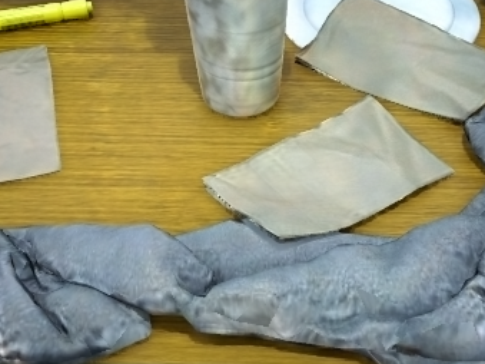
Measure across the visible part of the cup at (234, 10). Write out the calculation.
Actual span: about 7.4 cm
Opposite edges: (189, 20), (287, 0)
Apparent span = sqrt((287 - 189)^2 + (20 - 0)^2) = 100 px
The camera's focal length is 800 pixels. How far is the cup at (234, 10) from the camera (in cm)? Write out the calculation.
Depth = focal length * actual span / apparent span = 800 * 7.4 / 100 = 59.2 cm
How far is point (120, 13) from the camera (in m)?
0.75
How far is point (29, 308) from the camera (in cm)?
47.0
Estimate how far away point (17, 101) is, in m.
0.66
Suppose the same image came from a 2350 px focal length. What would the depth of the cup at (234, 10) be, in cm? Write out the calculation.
Depth = focal length * actual span / apparent span = 2350 * 7.4 / 100 = 173.9 cm
